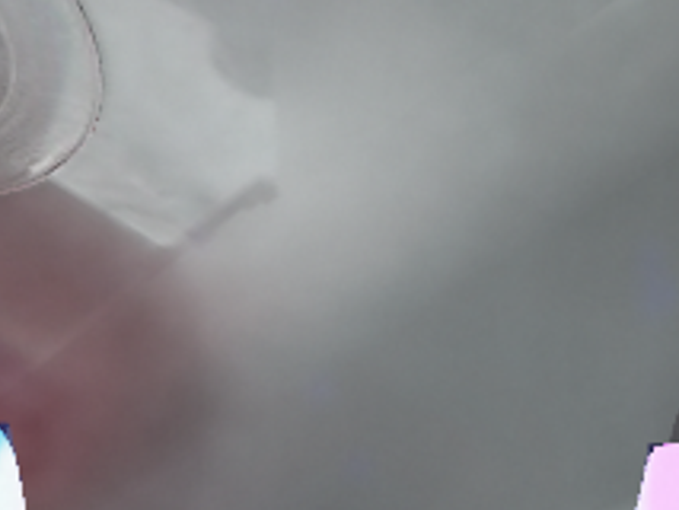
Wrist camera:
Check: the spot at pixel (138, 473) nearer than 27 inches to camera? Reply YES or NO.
YES
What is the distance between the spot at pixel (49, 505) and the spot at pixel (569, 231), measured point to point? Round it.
5 inches
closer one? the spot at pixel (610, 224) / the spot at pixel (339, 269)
The spot at pixel (610, 224)
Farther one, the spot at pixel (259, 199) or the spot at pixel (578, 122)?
The spot at pixel (259, 199)
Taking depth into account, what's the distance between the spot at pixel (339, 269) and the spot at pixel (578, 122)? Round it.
2 inches
